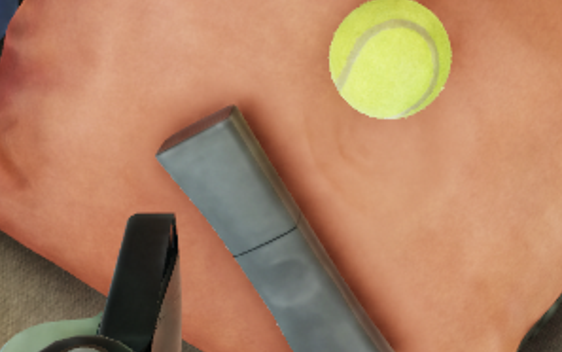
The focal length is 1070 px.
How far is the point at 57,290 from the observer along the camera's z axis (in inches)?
27.04

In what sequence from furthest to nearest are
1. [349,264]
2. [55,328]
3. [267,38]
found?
1. [349,264]
2. [267,38]
3. [55,328]

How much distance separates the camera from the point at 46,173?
0.630m

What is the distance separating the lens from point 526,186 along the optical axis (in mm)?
643

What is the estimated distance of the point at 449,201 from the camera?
632 millimetres

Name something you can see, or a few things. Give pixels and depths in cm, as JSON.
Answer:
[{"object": "tennis ball", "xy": [402, 72], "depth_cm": 54.0}]

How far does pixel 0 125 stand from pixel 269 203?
6.87 inches

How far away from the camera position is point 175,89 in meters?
0.597

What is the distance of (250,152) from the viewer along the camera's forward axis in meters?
0.585

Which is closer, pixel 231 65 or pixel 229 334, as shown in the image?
pixel 231 65

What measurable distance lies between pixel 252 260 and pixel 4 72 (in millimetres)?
189

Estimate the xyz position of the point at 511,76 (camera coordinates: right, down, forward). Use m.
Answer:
(0.134, -0.058, 0.624)

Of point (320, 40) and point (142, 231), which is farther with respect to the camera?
point (320, 40)

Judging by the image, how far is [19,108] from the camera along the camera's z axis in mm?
628

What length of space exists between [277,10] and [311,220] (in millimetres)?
126

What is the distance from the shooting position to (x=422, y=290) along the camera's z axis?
25.30 inches

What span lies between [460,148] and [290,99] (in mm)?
107

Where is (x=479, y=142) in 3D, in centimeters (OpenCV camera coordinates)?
(11.6, -1.9, 62.8)
